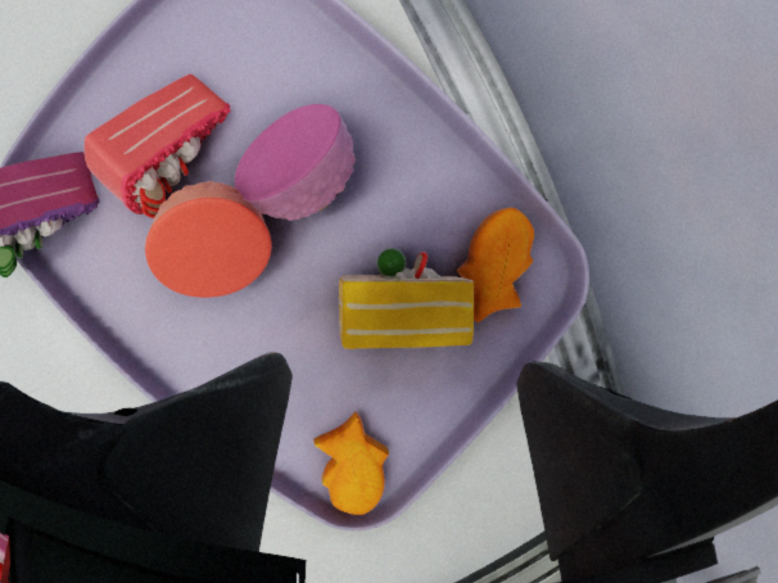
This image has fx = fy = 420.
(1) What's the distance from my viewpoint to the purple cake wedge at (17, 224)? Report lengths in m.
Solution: Approximately 0.13 m.
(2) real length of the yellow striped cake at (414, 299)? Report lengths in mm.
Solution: It measures roughly 65 mm.
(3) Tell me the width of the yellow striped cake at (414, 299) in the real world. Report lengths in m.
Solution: Looks like 0.04 m.
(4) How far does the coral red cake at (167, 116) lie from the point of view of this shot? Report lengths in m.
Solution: Roughly 0.16 m from the viewpoint.
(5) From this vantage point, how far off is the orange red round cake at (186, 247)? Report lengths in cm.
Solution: Approximately 16 cm.
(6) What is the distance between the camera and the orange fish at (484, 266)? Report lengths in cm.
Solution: Maybe 22 cm.
